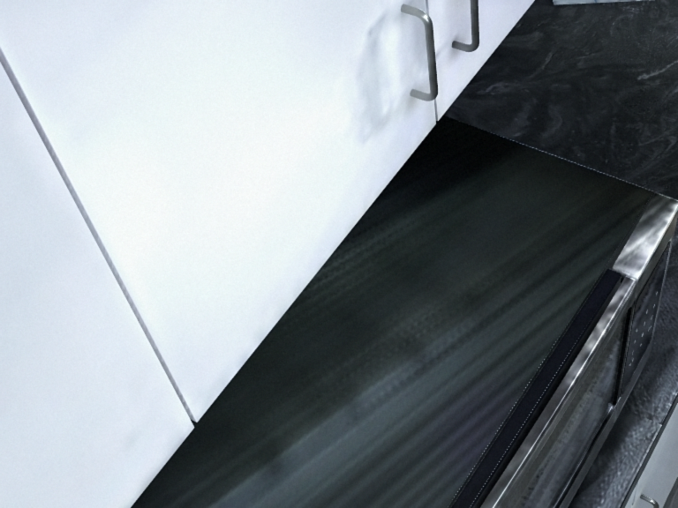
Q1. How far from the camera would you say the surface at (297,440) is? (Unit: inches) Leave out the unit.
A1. 36.6

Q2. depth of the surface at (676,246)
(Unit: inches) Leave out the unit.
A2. 56.3

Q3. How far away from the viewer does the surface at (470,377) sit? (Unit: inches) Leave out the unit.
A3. 37.2

